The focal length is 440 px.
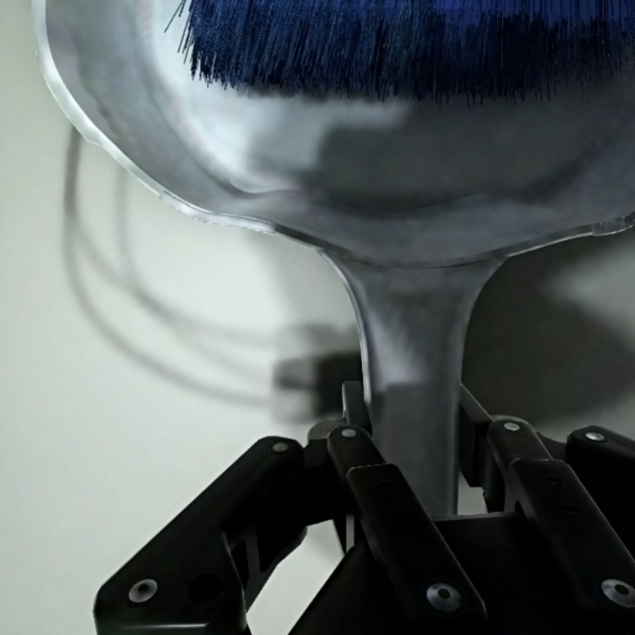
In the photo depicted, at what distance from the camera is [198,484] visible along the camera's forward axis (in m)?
0.208

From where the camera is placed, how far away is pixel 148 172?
0.463ft

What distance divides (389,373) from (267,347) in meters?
0.070

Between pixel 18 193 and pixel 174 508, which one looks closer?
pixel 18 193

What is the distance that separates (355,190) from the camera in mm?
187

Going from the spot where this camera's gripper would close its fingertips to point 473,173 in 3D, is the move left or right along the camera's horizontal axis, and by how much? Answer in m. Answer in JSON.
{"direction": "right", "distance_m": 0.036}

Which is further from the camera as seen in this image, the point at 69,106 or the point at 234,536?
the point at 69,106

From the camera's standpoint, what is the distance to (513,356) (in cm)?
20.2

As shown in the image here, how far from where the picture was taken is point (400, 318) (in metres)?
0.148

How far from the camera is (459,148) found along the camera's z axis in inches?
7.29

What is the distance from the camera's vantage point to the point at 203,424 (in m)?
0.204

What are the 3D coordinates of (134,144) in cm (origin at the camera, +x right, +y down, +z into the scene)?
(-6.2, -5.9, 14.8)

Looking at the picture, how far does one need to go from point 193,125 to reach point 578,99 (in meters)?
0.161

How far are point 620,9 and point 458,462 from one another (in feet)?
0.524

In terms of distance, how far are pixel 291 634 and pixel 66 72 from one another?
164 millimetres

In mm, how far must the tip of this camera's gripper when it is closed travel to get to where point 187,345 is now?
98

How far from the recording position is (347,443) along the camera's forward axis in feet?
0.373

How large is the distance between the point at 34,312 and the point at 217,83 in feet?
0.421

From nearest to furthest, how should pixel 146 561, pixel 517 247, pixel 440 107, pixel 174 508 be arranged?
pixel 146 561, pixel 517 247, pixel 440 107, pixel 174 508

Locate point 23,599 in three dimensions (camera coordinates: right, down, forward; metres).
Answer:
(-0.145, 0.139, 0.215)

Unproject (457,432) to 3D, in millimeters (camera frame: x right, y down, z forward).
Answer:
(45, 37, 141)

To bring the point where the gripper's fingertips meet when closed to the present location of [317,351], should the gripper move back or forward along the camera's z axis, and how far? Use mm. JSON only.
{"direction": "forward", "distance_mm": 35}

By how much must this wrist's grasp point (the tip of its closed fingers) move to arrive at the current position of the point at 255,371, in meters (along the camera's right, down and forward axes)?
(-0.059, -0.008, 0.036)

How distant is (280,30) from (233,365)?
13.2 cm

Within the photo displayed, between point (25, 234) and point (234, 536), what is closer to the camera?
point (234, 536)

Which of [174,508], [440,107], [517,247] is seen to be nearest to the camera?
[517,247]

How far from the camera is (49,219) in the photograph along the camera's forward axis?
0.190 m
